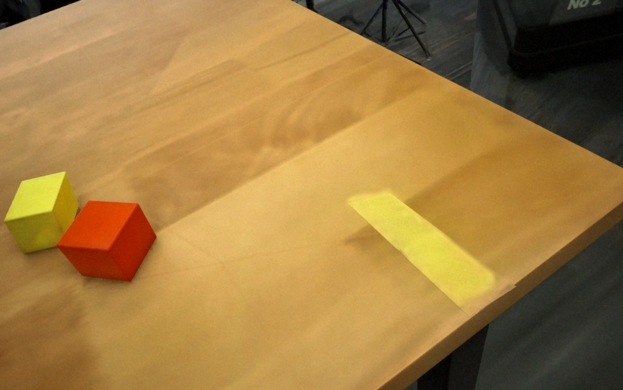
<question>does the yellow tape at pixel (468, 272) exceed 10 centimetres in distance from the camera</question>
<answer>yes</answer>
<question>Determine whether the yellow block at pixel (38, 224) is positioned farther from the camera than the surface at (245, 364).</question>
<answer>yes</answer>
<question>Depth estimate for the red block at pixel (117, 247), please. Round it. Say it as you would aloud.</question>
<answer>twenty-three centimetres</answer>
